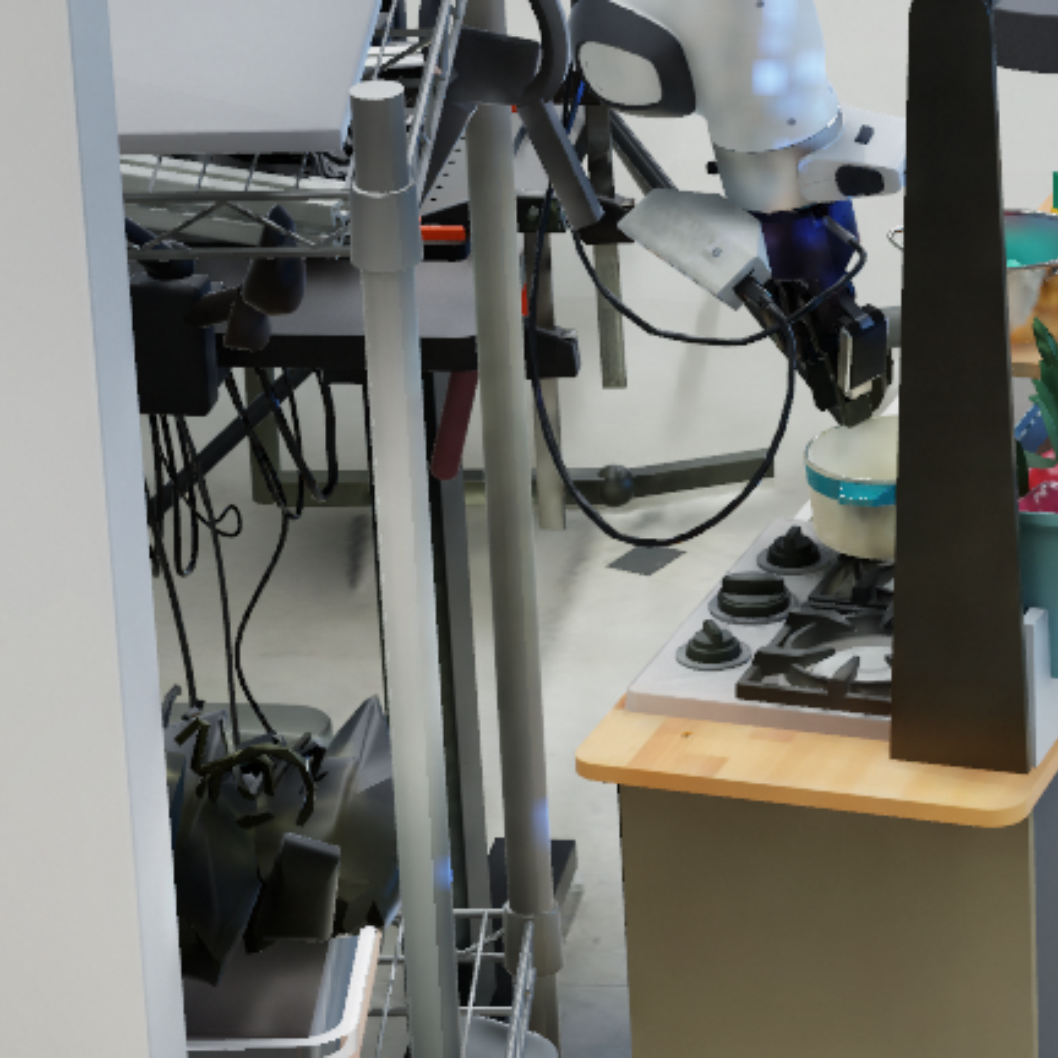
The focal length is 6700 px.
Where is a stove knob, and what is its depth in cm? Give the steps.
Pixel: (748, 596)
Endpoints: (717, 595), (790, 595)
Apparent size = 790 - 717 = 73 px
Physical size: about 4.8 cm
Depth = focal length * physical size / apparent size = 6700 * 4.8 / 73 = 440.5 cm
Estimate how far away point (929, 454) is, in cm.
412.2
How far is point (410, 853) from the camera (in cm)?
318.9
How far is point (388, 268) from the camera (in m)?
3.061
